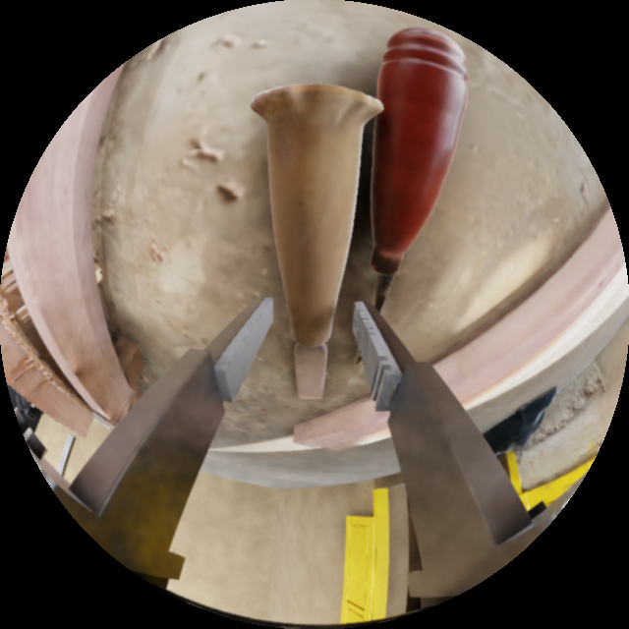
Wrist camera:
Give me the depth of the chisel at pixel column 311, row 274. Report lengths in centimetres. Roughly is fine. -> 8
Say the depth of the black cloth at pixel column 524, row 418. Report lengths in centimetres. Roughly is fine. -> 28
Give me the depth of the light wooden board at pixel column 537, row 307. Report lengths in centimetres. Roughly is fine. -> 10
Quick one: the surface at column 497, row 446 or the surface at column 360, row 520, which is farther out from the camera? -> surface at column 360, row 520
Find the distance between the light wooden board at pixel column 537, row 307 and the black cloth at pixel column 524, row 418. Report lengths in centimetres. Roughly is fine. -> 42
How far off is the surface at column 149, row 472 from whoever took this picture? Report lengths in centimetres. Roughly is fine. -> 2
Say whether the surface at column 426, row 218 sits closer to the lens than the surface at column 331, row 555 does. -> Yes
